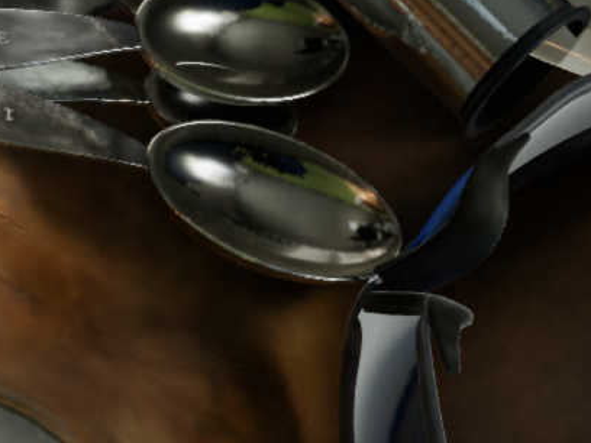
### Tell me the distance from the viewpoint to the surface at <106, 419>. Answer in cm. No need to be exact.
45 cm

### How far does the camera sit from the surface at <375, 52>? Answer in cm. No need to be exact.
53 cm

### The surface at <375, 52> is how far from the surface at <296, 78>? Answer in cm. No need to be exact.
2 cm

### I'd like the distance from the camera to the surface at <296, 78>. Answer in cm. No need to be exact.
51 cm

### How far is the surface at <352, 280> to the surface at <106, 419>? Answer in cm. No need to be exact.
6 cm

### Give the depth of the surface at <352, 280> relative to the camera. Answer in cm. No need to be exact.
49 cm

